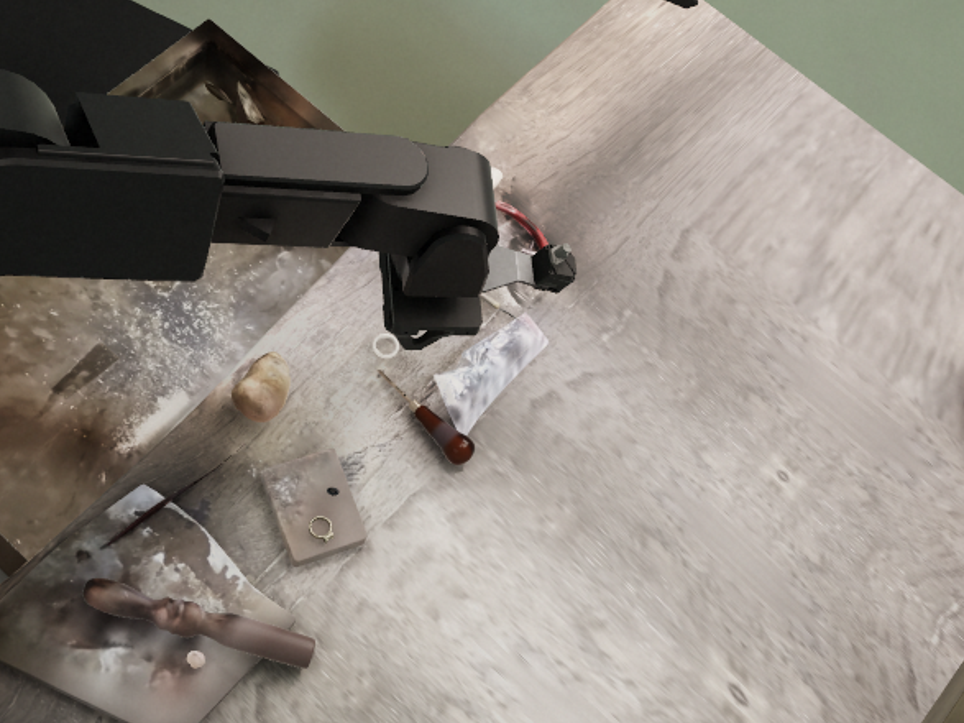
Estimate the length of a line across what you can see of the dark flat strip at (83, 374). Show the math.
Actual size ≈ 5.7 cm
Endpoints: (61, 395), (110, 350)
Size in the image = sqrt((110 - 61)^2 + (395 - 350)^2) = 67 px
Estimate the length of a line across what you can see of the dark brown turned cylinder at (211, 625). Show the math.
Actual size ≈ 17.2 cm
Endpoints: (82, 589), (315, 655)
Size in the image = sqrt((315 - 82)^2 + (655 - 589)^2) = 242 px
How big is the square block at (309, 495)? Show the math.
Actual size ≈ 8.0 cm
Endpoints: (296, 458), (331, 555)
Size in the image = sqrt((331 - 296)^2 + (555 - 458)^2) = 103 px
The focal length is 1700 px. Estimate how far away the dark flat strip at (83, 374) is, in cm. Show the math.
Depth = focal length * actual size / size in the image = 1700 * 5.7 / 67 = 144.6 cm
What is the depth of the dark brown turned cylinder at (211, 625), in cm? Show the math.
Depth = focal length * actual size / size in the image = 1700 * 17.2 / 242 = 120.8 cm
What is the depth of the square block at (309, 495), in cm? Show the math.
Depth = focal length * actual size / size in the image = 1700 * 8.0 / 103 = 132.0 cm
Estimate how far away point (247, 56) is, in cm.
155.6
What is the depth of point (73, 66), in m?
1.796
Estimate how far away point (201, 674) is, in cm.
121.4
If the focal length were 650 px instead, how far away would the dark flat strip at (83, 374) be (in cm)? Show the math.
Depth = focal length * actual size / size in the image = 650 * 5.7 / 67 = 55.3 cm
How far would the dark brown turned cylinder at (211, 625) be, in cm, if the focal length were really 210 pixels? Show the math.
Depth = focal length * actual size / size in the image = 210 * 17.2 / 242 = 14.9 cm
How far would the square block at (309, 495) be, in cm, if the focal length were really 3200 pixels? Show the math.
Depth = focal length * actual size / size in the image = 3200 * 8.0 / 103 = 248.5 cm
